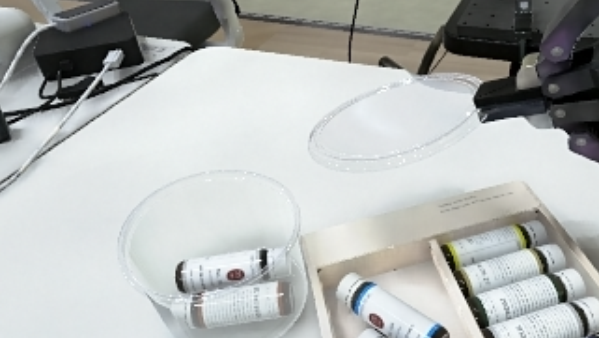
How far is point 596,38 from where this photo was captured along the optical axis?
537 millimetres

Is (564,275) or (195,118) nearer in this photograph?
(564,275)

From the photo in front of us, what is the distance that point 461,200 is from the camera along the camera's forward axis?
1.269 feet

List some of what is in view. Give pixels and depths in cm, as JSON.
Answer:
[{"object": "clear plastic container", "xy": [209, 225], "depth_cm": 40.7}]

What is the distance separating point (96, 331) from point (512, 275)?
0.954 feet

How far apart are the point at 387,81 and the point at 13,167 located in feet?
1.330

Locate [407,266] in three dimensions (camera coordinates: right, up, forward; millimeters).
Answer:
(84, -72, 380)

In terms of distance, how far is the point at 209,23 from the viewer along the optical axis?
1.632 meters

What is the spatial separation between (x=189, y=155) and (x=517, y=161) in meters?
0.324

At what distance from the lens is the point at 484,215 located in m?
0.370

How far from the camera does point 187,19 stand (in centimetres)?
160.9

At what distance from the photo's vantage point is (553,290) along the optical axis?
31.4 cm

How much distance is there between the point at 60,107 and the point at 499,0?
1.875 ft

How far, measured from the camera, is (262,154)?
527 mm

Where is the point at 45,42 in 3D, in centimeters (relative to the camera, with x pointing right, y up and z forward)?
(-32.5, 17.1, 73.7)

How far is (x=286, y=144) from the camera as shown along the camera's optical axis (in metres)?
0.533
